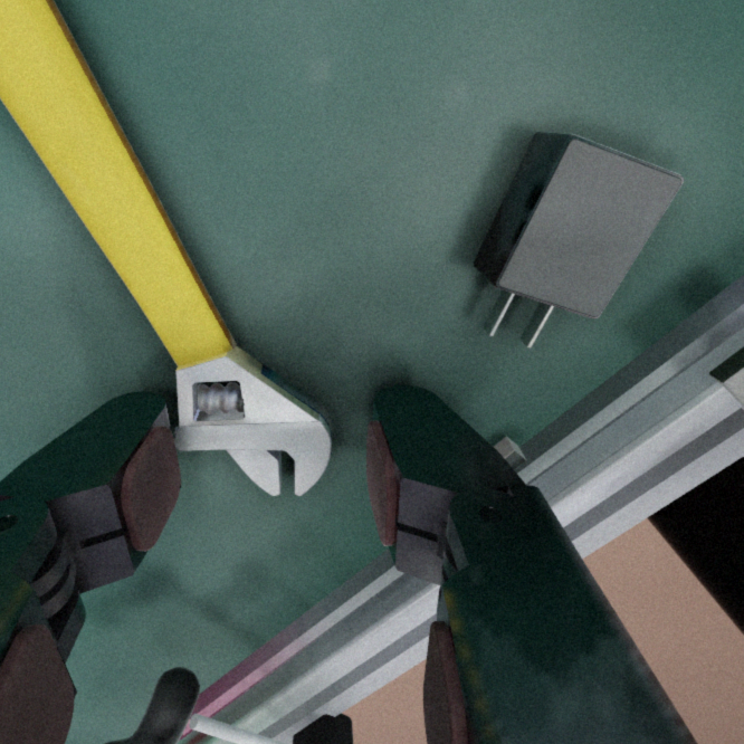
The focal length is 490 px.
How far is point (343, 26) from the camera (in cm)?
12.3
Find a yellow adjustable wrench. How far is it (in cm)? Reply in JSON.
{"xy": [1, 0], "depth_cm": 11.3}
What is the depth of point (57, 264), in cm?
15.0
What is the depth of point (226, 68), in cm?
12.7
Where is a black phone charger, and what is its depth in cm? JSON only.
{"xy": [560, 184], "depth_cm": 11.9}
